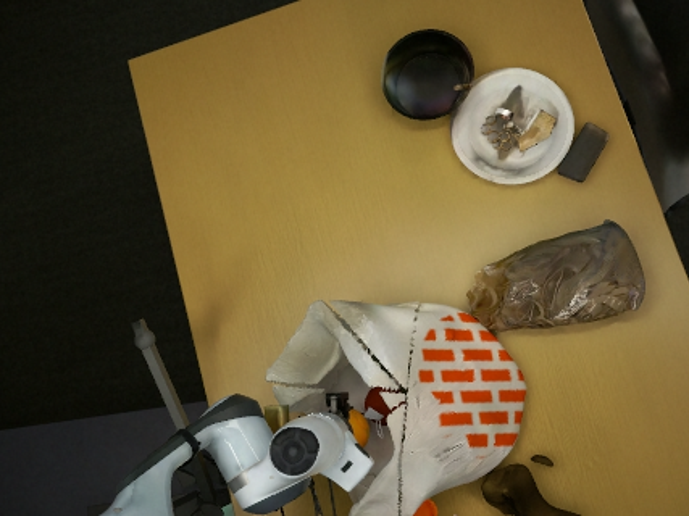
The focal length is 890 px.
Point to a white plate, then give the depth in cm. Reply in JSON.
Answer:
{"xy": [481, 97], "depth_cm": 172.3}

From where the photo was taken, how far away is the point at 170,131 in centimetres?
183.4

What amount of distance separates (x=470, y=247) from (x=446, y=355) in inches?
9.32

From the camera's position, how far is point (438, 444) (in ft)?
4.795

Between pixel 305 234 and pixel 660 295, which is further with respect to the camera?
pixel 305 234

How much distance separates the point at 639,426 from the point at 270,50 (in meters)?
1.019

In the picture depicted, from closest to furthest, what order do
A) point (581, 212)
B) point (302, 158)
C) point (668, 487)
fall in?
point (668, 487) < point (581, 212) < point (302, 158)

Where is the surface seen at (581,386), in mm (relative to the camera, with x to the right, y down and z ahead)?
(423, 229, 1590)

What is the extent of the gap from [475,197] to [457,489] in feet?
1.769

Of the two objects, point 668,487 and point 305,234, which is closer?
point 668,487

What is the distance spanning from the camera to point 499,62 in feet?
5.700

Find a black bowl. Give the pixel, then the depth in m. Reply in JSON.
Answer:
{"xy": [431, 78], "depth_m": 1.752}

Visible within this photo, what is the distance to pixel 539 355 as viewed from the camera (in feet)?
5.292

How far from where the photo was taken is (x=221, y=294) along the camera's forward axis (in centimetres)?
174.4

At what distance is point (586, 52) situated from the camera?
1.710 m

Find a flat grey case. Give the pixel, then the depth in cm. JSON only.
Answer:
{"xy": [586, 152], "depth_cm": 165.6}

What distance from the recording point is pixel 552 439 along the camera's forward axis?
1.580 meters

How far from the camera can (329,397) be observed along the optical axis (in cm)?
150.7

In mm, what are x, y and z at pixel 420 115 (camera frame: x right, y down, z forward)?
(148, -279, 1743)

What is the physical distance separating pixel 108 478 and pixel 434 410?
760 mm
